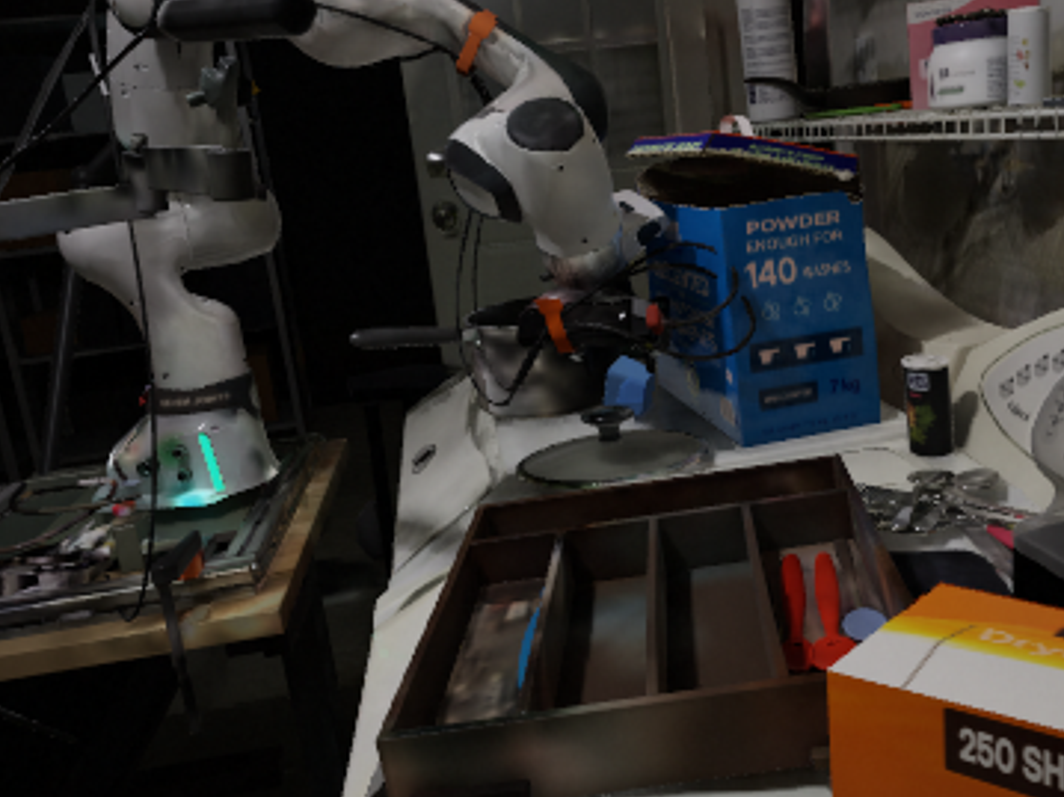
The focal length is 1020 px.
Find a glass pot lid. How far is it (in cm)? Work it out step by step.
Position in the image: (552, 463)
Endpoints: (548, 447), (707, 447)
Size in pixels = 707 - 548 = 159 px
Physical size ≈ 16.9 cm
Distance from the camera = focal length × physical size / size in pixels = 1020 × 16.9 / 159 = 108.4 cm
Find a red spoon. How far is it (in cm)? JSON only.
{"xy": [831, 653], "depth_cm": 58.8}
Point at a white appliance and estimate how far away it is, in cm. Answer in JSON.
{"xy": [428, 466], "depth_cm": 125.0}
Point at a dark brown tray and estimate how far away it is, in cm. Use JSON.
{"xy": [695, 611], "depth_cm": 68.1}
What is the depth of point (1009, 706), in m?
0.347
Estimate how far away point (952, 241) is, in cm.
164.7
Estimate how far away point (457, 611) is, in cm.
68.0
